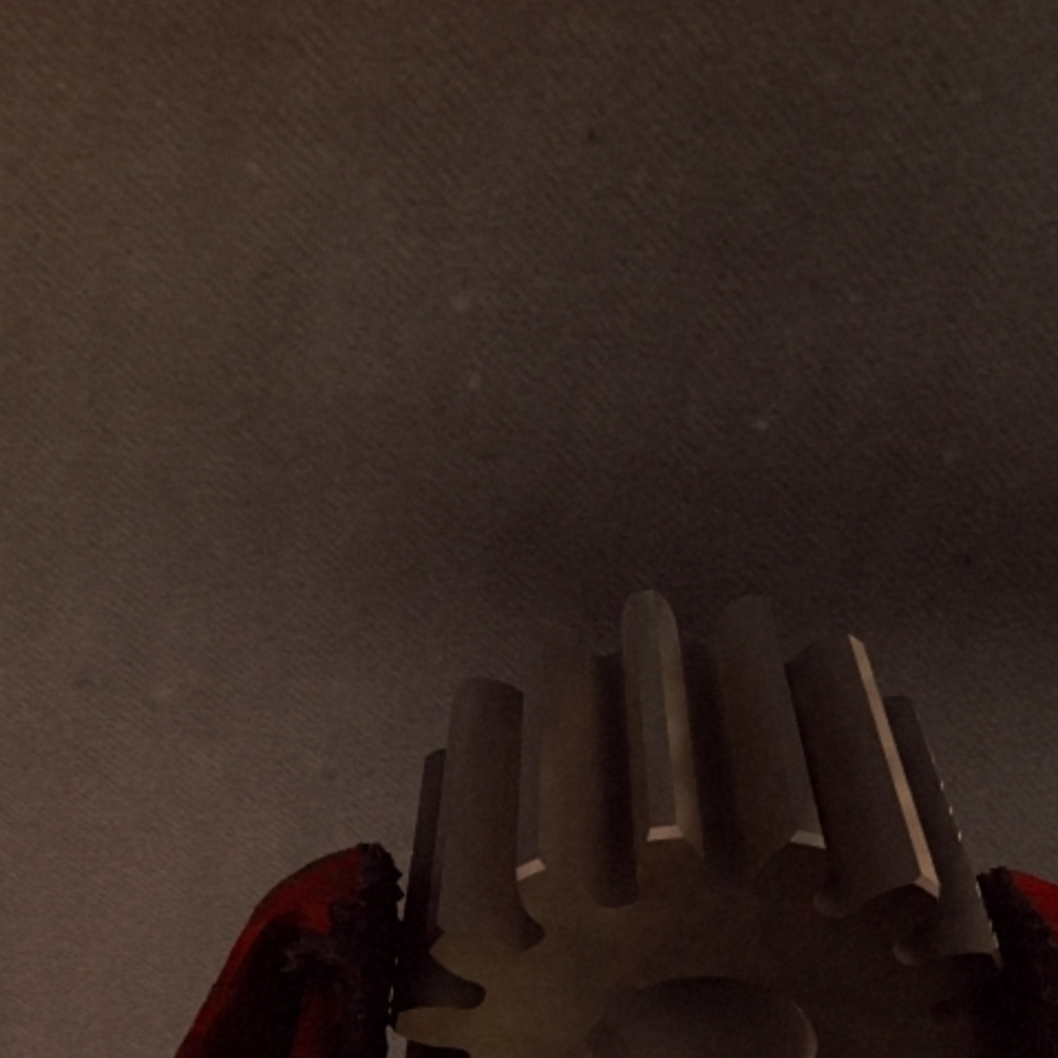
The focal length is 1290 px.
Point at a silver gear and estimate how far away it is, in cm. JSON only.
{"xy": [643, 873], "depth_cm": 7.9}
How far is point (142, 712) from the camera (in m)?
0.167
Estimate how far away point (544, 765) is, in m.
0.086
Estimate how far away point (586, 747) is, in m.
0.091
